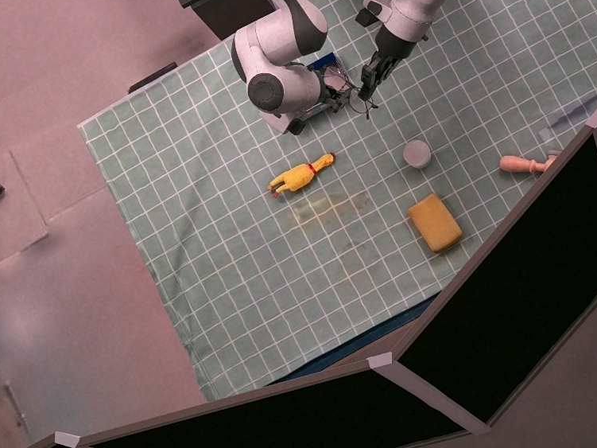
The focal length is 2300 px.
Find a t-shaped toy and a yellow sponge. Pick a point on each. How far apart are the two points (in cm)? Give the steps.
T-shaped toy: at (511, 161), depth ≈ 463.4 cm
Yellow sponge: at (435, 225), depth ≈ 463.8 cm
Gap across the image ≈ 20.0 cm
Depth gap = 463.8 - 463.4 = 0.4 cm
Straight-line distance = √(gap across the image² + depth gap²) = √(20.0² + 0.4²) = 20.0 cm
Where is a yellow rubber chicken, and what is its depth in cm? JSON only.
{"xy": [299, 179], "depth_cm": 471.6}
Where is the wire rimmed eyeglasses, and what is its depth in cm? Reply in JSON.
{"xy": [332, 72], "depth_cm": 449.6}
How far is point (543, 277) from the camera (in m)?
4.331
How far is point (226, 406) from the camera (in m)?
3.663
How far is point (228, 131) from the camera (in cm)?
479.4
